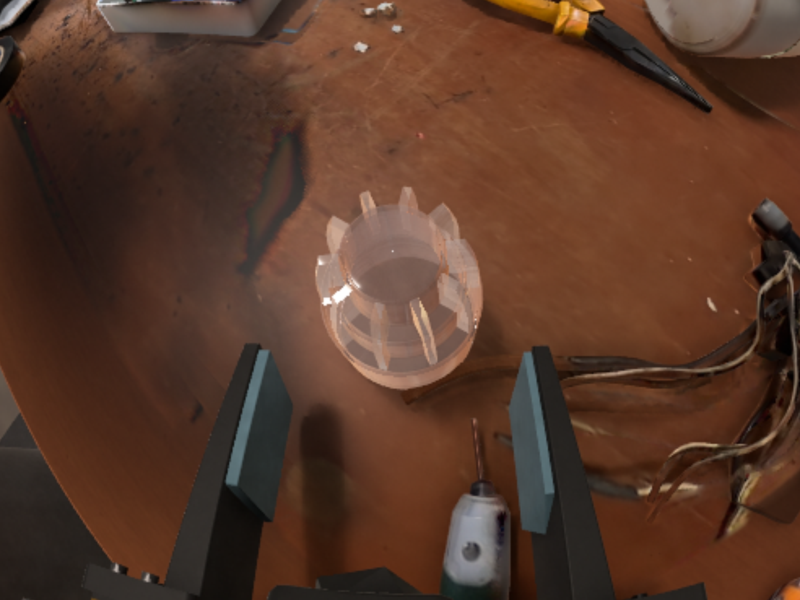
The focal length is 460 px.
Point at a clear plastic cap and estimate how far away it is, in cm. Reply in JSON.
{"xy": [407, 301], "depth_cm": 9.6}
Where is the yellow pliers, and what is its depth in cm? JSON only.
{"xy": [582, 15], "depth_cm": 19.8}
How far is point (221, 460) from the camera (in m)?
0.089
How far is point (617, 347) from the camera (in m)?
0.157
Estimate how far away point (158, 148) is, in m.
0.190
